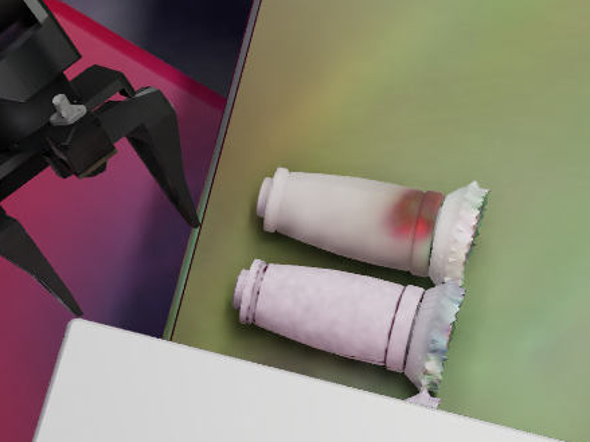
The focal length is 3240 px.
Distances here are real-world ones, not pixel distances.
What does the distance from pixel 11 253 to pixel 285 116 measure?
247 millimetres

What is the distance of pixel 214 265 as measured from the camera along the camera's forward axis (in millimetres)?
1883

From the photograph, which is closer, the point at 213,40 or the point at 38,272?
the point at 38,272

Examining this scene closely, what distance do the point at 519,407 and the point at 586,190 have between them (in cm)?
14.5

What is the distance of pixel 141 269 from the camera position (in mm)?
2140

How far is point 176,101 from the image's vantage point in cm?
219.3

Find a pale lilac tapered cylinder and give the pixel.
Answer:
(324, 316)

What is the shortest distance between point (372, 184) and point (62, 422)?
546 mm

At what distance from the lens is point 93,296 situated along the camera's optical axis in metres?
2.132

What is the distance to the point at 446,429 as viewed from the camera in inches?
53.37

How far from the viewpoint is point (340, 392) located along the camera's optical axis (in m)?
1.359

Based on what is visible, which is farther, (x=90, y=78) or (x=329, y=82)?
(x=329, y=82)

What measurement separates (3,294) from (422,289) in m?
0.394

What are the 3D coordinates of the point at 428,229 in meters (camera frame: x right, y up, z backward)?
(0.076, -0.005, -1.844)

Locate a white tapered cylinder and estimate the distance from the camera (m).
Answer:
[376, 216], 1.849 m

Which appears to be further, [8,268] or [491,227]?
[8,268]

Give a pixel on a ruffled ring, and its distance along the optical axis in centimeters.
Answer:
[419, 348], 181.4 centimeters

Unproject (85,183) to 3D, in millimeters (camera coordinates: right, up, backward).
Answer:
(-140, 25, -2165)

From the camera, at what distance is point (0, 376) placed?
83.03 inches

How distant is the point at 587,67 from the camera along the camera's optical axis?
1.950 m
